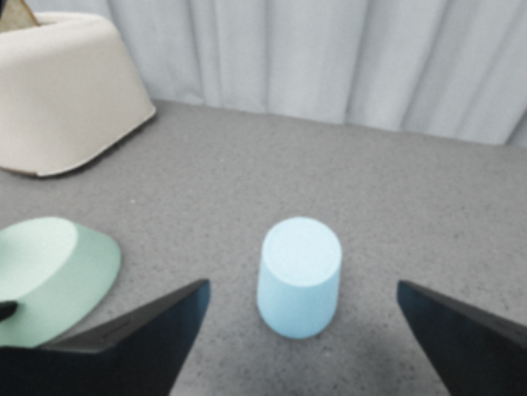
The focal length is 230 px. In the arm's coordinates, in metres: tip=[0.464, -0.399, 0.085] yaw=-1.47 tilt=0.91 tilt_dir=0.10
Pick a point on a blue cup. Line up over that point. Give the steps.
Blue cup: at (292, 255)
Spot straight below the gripper: (294, 348)
Gap right in the image ≈ -0.004 m
Gap up in the image ≈ 0.039 m
Image right, in the arm's axes = (cos(yaw), sin(yaw)) = (cos(-1.47), sin(-1.47)) = (0.101, -0.995)
Image up, in the arm's axes = (-sin(yaw), cos(yaw)) = (0.995, 0.101)
Move = gap right · image right + gap up · image up = -0.004 · (0.101, -0.995) + 0.039 · (0.995, 0.101) = (0.038, 0.008) m
New position = tip + move = (0.464, -0.399) + (0.038, 0.008) = (0.502, -0.391) m
Distance to move = √(0.038² + 0.008²) = 0.039 m
Lined up already (within 0.02 m)? 0.039 ≥ 0.02, so no
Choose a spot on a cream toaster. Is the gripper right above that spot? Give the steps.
Cream toaster: at (31, 105)
Spot straight below the gripper: (294, 348)
Gap right in the image ≈ -0.311 m
Gap up in the image ≈ 0.219 m
Image right, in the arm's axes = (cos(yaw), sin(yaw)) = (cos(-1.47), sin(-1.47)) = (0.101, -0.995)
Image up, in the arm's axes = (-sin(yaw), cos(yaw)) = (0.995, 0.101)
Move = gap right · image right + gap up · image up = -0.311 · (0.101, -0.995) + 0.219 · (0.995, 0.101) = (0.186, 0.332) m
New position = tip + move = (0.464, -0.399) + (0.186, 0.332) = (0.650, -0.067) m
Distance to move = √(0.186² + 0.332²) = 0.381 m
Lined up (within 0.02 m)? 0.381 ≥ 0.02, so no
